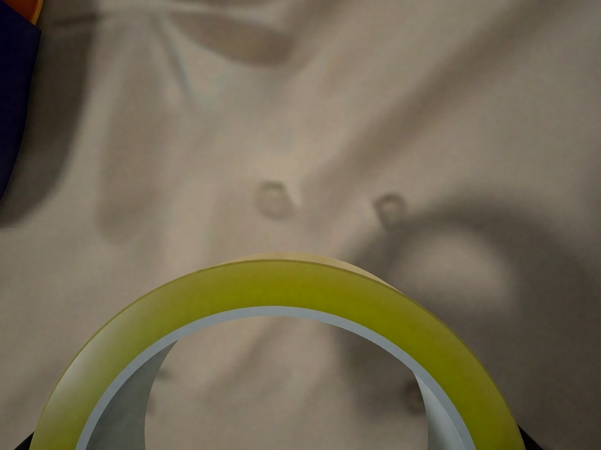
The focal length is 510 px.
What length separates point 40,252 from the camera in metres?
0.246

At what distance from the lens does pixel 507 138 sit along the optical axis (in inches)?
9.80

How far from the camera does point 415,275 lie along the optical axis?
0.815ft

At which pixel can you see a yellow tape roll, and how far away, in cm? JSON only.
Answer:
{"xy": [332, 289], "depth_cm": 9.6}

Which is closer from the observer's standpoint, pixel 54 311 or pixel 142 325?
pixel 142 325

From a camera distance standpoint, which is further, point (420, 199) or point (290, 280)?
point (420, 199)

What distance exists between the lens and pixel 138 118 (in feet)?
0.809

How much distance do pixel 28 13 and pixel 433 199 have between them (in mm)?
214

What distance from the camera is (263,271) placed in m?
0.096

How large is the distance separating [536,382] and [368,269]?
98 millimetres

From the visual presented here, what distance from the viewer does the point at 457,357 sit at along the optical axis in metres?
0.095

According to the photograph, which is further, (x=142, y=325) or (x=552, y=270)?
(x=552, y=270)

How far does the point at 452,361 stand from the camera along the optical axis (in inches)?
3.74

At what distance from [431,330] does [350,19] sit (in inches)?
7.70

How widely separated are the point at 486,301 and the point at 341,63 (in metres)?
0.136

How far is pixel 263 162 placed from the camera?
0.247 m

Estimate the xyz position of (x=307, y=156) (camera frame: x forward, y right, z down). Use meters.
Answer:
(0.244, 0.003, -0.033)

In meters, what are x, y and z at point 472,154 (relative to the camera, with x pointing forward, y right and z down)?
(0.249, 0.084, -0.034)
